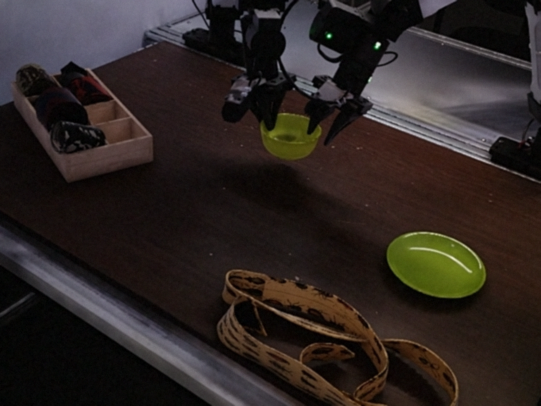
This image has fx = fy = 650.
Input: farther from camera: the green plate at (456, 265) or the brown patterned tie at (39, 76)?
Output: brown patterned tie
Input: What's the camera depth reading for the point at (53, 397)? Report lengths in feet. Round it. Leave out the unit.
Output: 5
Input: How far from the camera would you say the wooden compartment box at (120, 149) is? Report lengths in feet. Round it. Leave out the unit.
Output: 4
